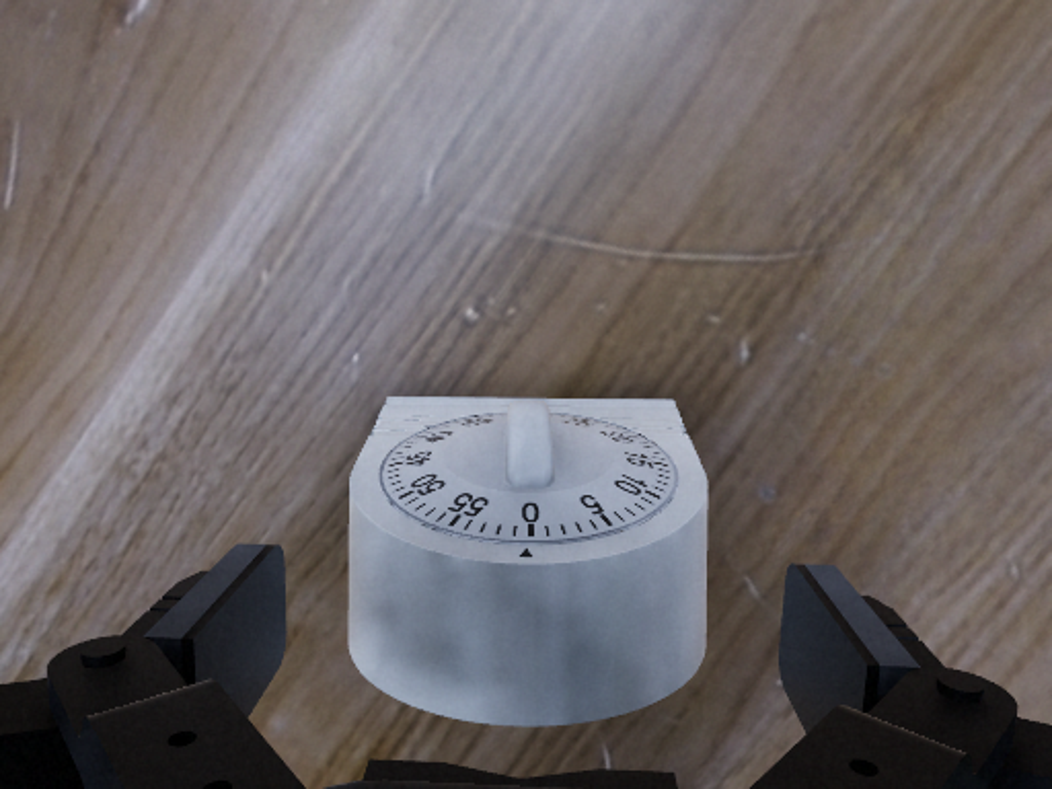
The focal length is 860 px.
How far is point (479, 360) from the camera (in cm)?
23.3
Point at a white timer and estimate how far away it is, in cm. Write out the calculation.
Pixel: (453, 549)
Endpoints: (349, 560), (706, 564)
Size in the image = √((706 − 349)² + (564 − 560)²) = 357 px
Real size ≈ 7.1 cm
Distance = focal length × real size ÷ size in the image = 860 × 7.1 ÷ 357 = 17.1 cm
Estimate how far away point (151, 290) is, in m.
0.231
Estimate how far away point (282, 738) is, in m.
0.253
